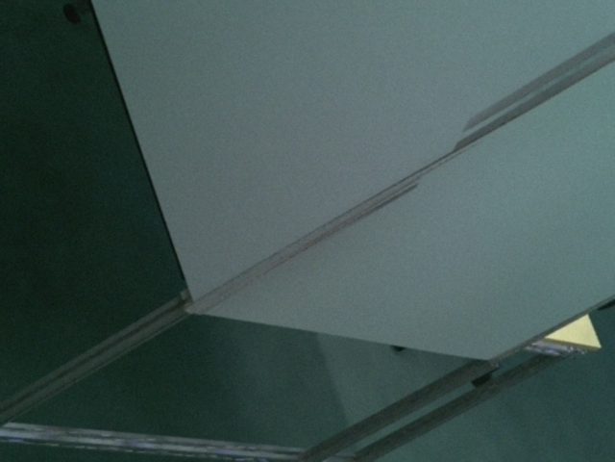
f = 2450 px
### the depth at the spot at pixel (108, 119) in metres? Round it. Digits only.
5.7

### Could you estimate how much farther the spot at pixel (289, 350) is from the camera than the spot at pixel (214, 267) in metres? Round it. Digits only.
1.7

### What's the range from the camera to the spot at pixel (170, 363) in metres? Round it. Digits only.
5.4

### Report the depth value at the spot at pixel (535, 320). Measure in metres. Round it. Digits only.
4.8

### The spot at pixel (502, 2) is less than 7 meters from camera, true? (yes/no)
Yes.

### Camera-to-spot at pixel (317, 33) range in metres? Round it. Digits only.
4.1

